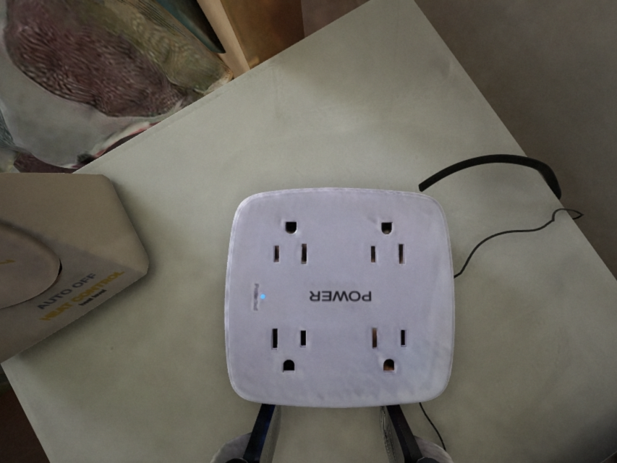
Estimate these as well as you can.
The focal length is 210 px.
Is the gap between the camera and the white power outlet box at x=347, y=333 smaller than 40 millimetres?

no

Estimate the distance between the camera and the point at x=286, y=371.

97 millimetres

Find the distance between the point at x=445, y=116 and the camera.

140 millimetres

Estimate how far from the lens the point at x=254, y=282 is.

100 millimetres

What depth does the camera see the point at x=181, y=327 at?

142 millimetres

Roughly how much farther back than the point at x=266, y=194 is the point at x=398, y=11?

45 millimetres

